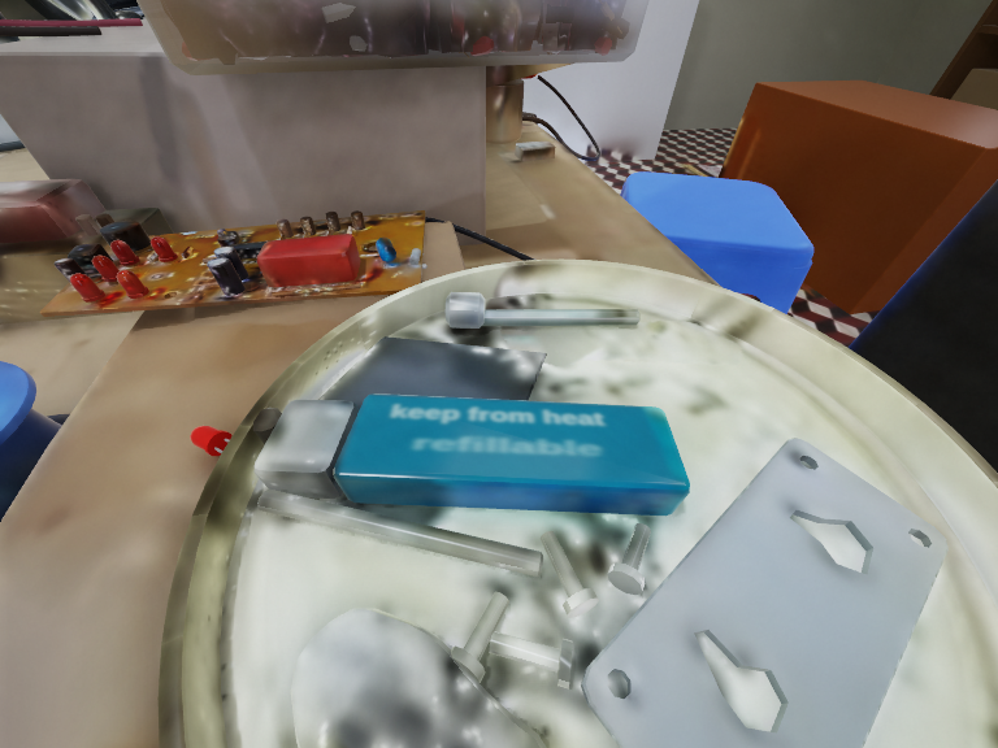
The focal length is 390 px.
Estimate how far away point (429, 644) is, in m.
0.058
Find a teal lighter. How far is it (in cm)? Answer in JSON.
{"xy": [519, 449], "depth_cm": 7.5}
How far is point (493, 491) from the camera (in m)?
0.072
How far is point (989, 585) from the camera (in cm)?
6.9
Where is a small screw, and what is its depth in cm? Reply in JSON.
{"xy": [497, 644], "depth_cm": 6.0}
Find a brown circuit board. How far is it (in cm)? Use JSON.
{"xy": [234, 257], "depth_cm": 13.0}
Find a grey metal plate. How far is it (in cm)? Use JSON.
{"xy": [754, 613], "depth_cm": 6.5}
